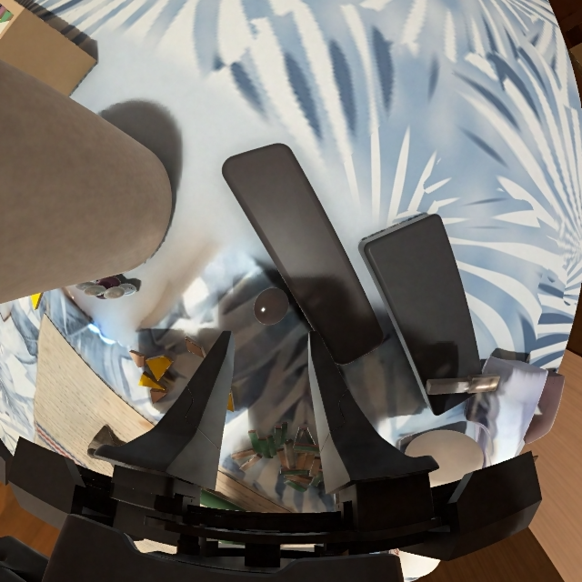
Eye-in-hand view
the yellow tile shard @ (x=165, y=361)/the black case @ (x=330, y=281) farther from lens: yellow tile shard
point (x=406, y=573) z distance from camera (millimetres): 166
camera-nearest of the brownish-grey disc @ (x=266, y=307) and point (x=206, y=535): point (x=206, y=535)
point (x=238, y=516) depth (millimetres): 73
